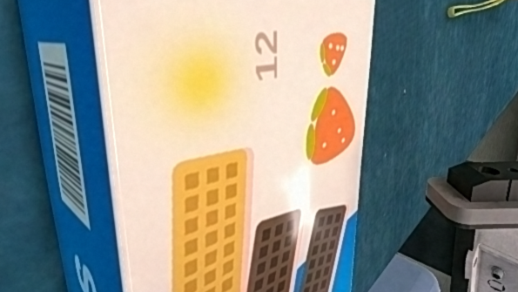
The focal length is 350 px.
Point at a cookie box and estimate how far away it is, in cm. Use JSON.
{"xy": [218, 213], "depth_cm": 8.6}
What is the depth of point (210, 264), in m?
0.087
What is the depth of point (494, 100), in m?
0.525
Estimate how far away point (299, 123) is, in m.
0.103
